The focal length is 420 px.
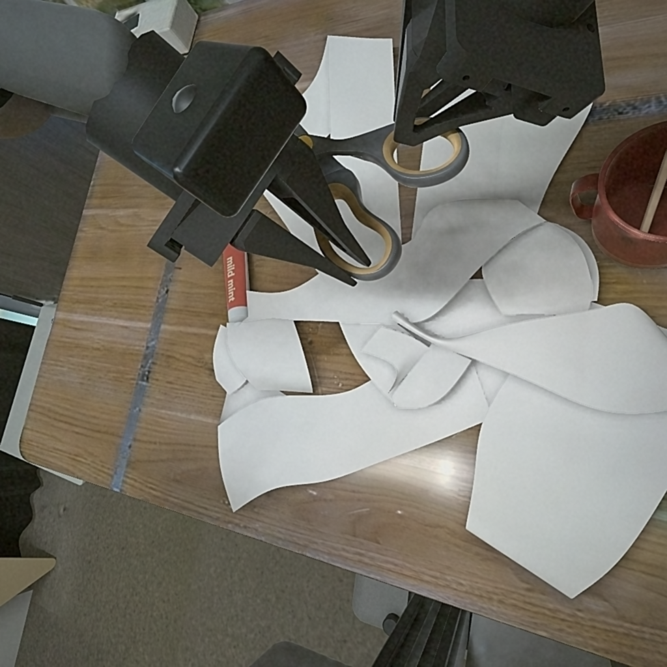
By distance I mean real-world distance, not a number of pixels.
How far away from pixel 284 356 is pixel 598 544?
317 millimetres

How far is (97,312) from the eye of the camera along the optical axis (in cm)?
62.2

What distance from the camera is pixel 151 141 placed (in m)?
0.12

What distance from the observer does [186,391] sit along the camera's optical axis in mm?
527

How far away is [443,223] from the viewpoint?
0.41 meters

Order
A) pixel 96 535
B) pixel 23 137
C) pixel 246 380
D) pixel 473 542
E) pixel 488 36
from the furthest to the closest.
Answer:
pixel 96 535 → pixel 23 137 → pixel 246 380 → pixel 473 542 → pixel 488 36

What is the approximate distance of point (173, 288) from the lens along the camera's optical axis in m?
0.57

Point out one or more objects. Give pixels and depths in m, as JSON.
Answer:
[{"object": "grey scissors", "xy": [376, 143], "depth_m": 0.252}, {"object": "toothpaste tube", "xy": [235, 296], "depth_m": 0.498}, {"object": "wooden toothbrush", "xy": [656, 191], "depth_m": 0.326}]

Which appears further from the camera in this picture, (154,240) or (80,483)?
(80,483)

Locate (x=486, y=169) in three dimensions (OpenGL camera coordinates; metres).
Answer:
(0.158, 0.170, -0.431)

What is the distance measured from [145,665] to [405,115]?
1.89 m

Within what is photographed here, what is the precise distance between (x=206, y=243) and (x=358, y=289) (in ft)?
0.90

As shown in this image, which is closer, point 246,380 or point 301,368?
point 301,368

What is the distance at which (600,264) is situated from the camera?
377 millimetres

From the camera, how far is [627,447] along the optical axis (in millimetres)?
335

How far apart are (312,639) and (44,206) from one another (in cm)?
180.4

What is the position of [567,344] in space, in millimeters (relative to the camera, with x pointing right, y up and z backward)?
(195, -9, -347)

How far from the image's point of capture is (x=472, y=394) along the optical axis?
0.39 m
